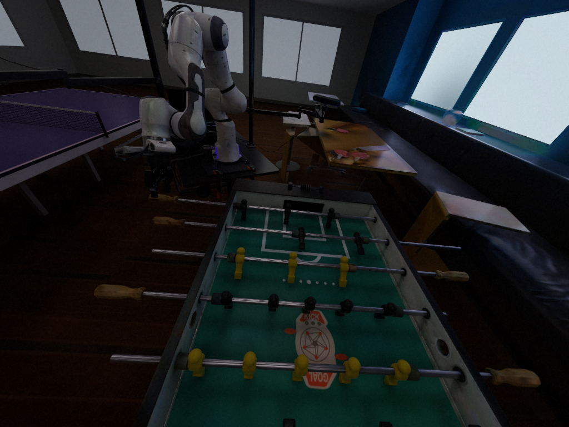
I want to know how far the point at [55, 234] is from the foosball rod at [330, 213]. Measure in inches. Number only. 88.5
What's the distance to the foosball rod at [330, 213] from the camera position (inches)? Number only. 36.6
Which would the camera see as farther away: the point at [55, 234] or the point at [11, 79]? point at [55, 234]
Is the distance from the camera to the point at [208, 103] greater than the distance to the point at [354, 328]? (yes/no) Yes
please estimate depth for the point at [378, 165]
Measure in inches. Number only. 66.2
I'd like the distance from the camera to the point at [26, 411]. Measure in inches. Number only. 34.7
